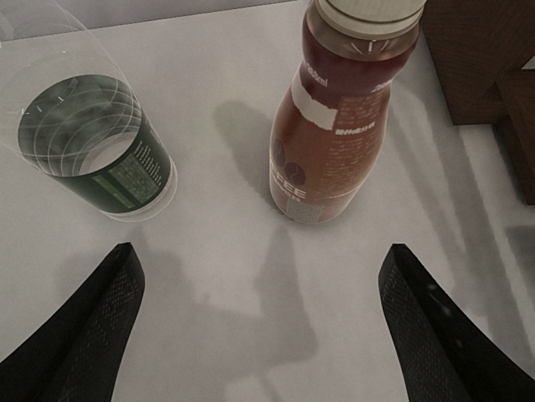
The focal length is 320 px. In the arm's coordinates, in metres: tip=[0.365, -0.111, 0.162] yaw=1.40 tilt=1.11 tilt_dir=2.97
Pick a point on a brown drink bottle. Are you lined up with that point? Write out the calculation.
Brown drink bottle: at (338, 56)
Going straight down, the gripper lands at: (263, 288)
Error right in the picture ≈ 0.024 m
Error up in the picture ≈ 0.055 m
Picture right, in the arm's axes = (cos(yaw), sin(yaw)) = (cos(1.40), sin(1.40)) = (0.170, 0.985)
Picture up, in the arm's axes = (-sin(yaw), cos(yaw)) = (-0.985, 0.170)
Move = error right · picture right + error up · picture up = 0.024 · (0.170, 0.985) + 0.055 · (-0.985, 0.170) = (-0.050, 0.033) m
Target = tip + move = (0.365, -0.111) + (-0.050, 0.033) = (0.315, -0.078) m
Distance to move = √((-0.050)² + 0.033²) = 0.060 m
Lined up (within 0.02 m)? 0.060 ≥ 0.02, so no
